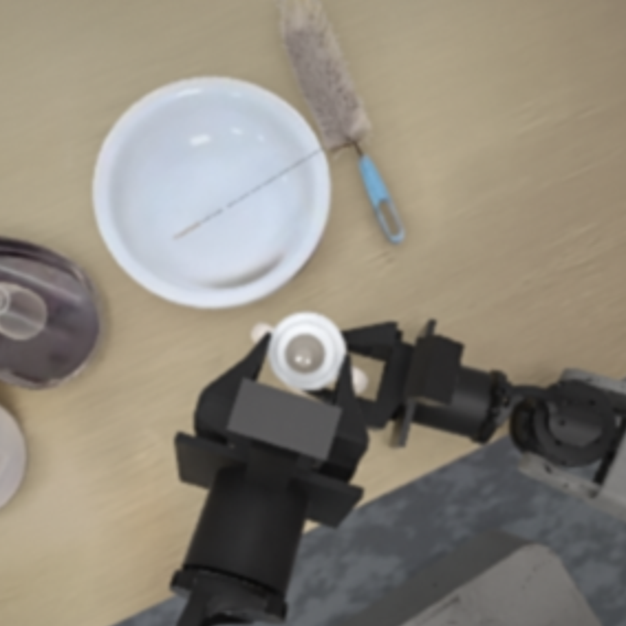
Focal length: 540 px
Q: Give me the depth of the white collar near (307,325). (in m) No need to be exact. Just the number.
A: 0.34
Q: distance from camera to the bottle brush near (307,27)? (in m) No need to be exact. Just the number.
A: 0.54
Q: I want to know how far the point at (230,475) is from the camera. (in m) No need to be exact. Just the number.
A: 0.27
Q: Need depth of the point at (98,170) from the camera. (in m) No need to be exact. Just the number.
A: 0.47
Q: So how far away from us is the point at (402,239) in this picture? (in m) No need to be exact. Just the number.
A: 0.52
Q: How much distance separates the camera from the white round dish near (157,179)? (in m) No need to be exact. Just the number.
A: 0.52
